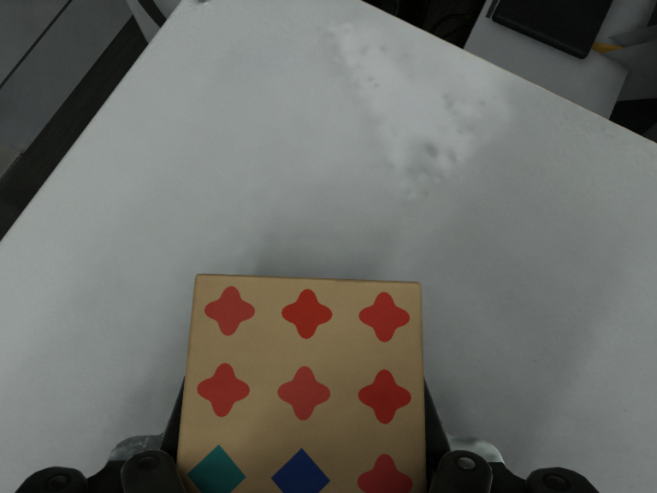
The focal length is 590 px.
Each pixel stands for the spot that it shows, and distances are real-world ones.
| the point at (x=613, y=228) ↔ the point at (x=363, y=34) distance | 5.7 inches |
| farther from lens, the point at (x=363, y=34) or the point at (x=166, y=293) | the point at (x=363, y=34) |
| the point at (x=613, y=228) camera range | 10.4 inches |
| the point at (x=202, y=87) depth from viewpoint | 10.8 inches |
